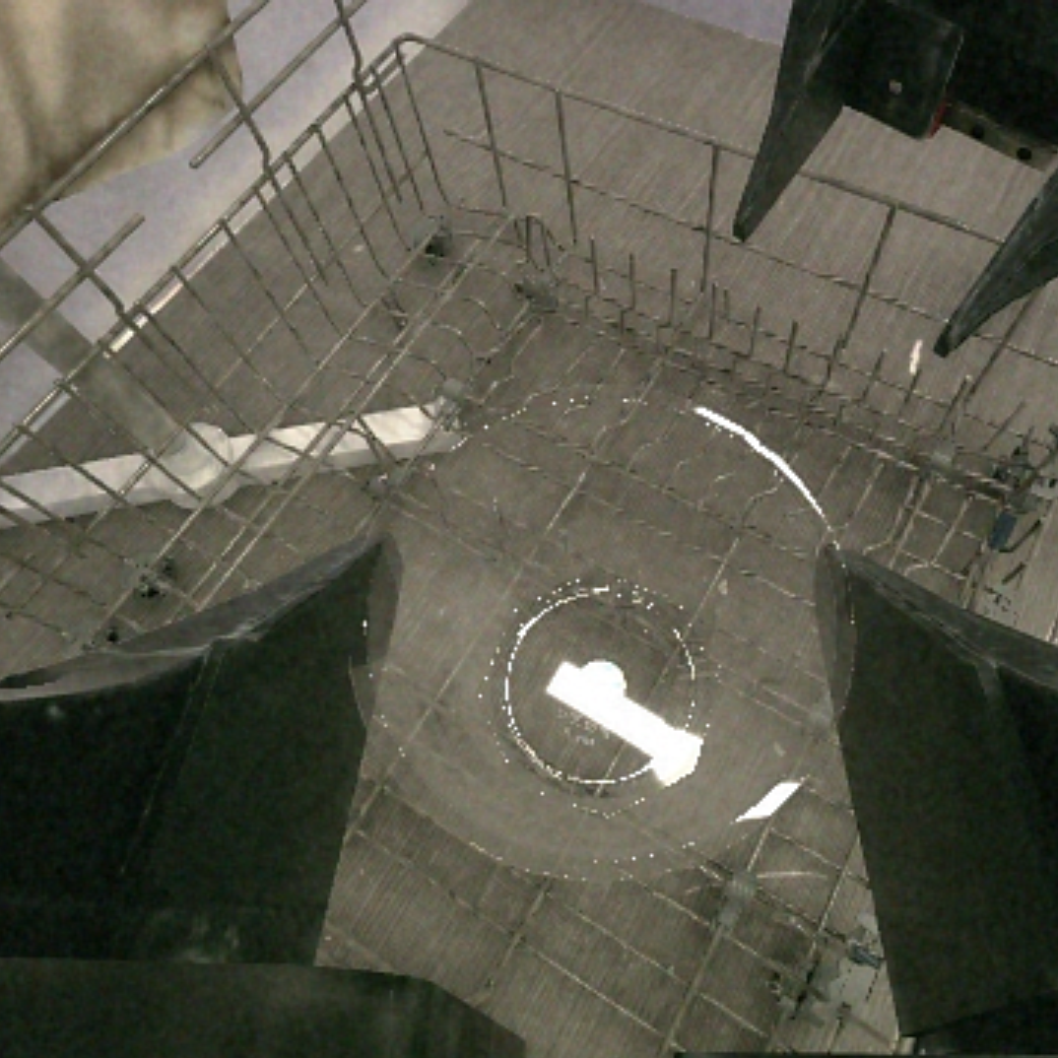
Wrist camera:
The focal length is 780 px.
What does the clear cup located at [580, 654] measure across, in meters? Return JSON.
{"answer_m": 0.082}
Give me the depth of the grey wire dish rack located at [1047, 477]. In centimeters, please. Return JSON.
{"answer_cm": 44.4}
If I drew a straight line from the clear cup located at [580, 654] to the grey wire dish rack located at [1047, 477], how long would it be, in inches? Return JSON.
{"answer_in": 14.0}
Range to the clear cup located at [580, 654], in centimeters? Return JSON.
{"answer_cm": 20.8}
